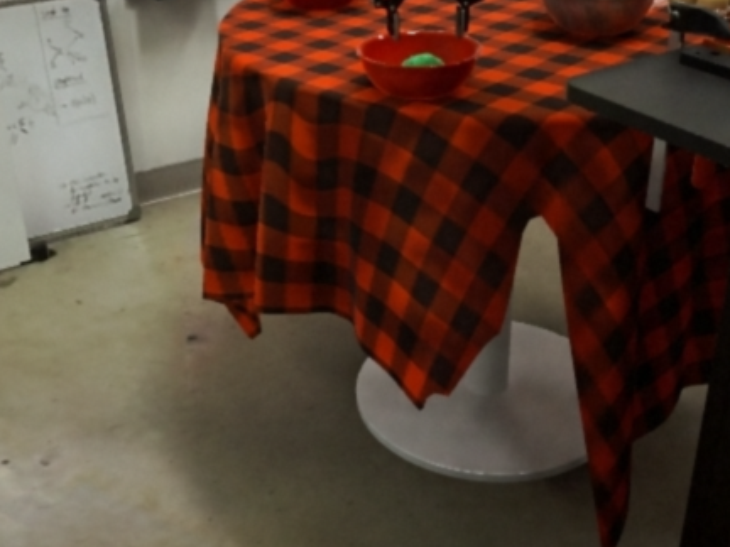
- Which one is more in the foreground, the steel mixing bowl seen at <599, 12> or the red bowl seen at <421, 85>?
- the red bowl
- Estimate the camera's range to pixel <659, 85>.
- It's roughly 1.05 m from the lens.
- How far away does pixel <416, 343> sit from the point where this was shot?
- Somewhere near 1.35 m.
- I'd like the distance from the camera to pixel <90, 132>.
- Its depth is about 2.52 m.
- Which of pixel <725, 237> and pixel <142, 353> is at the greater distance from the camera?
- Pixel <142, 353> is farther.
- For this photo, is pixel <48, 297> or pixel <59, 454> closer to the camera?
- Pixel <59, 454> is nearer the lens.
